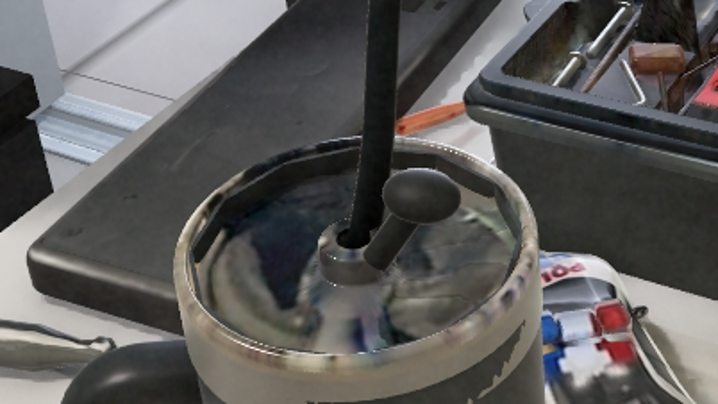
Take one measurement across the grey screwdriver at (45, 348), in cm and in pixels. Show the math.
Actual size: about 2.3 cm
Edge pixels: (42, 371), (48, 327)
Apparent size = sqrt((48 - 42)^2 + (371 - 327)^2) = 44 px
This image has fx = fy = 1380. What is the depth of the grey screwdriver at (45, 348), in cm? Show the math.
Depth = focal length * actual size / apparent size = 1380 * 2.3 / 44 = 72.1 cm
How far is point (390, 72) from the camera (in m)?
0.37
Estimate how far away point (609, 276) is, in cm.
67.6
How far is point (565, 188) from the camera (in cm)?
73.6
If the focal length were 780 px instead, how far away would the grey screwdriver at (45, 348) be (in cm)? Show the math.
Depth = focal length * actual size / apparent size = 780 * 2.3 / 44 = 40.8 cm
